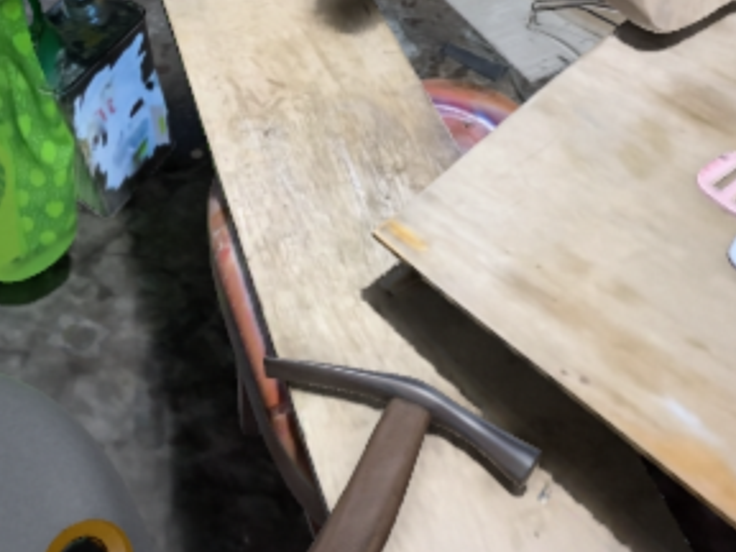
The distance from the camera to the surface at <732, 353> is 0.468m.
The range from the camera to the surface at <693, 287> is 0.490m.
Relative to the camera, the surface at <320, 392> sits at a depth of 0.534m.
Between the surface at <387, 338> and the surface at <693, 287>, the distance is 0.174m.
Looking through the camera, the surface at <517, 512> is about 0.499m away.
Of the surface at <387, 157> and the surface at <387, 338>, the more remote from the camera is the surface at <387, 157>.
